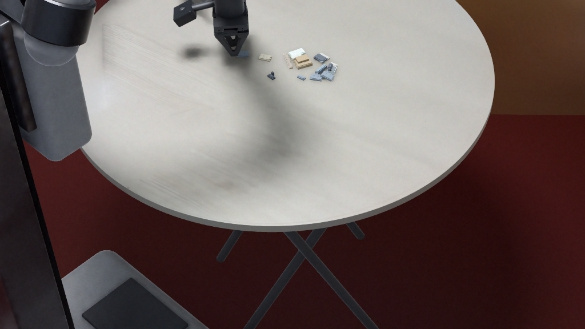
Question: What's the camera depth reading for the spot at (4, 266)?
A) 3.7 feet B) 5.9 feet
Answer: B

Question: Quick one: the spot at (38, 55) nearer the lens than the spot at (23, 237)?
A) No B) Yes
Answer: B

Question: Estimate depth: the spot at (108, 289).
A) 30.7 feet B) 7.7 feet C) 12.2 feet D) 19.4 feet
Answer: B

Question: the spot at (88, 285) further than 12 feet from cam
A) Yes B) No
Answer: B

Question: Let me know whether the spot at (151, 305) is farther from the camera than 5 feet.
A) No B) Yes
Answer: B

